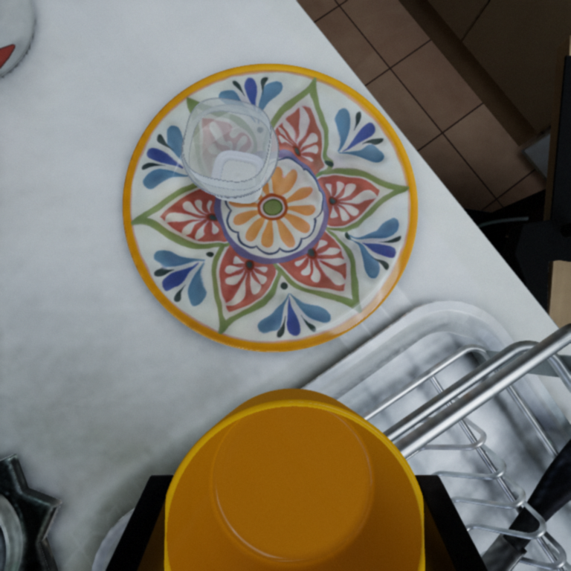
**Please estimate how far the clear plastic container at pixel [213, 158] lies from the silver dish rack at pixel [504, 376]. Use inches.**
10.6 inches.

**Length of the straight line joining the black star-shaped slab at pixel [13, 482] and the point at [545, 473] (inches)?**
16.9 inches.

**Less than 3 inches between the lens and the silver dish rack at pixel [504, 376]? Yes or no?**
No.

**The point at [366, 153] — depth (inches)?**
11.3 inches.

